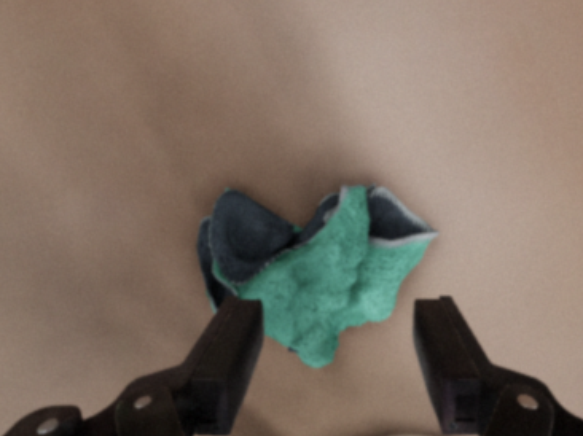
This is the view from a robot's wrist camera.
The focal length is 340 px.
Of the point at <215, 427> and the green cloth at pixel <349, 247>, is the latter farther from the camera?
Yes

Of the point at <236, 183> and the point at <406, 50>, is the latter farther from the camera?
No

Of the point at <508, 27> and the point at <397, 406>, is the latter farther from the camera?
Yes

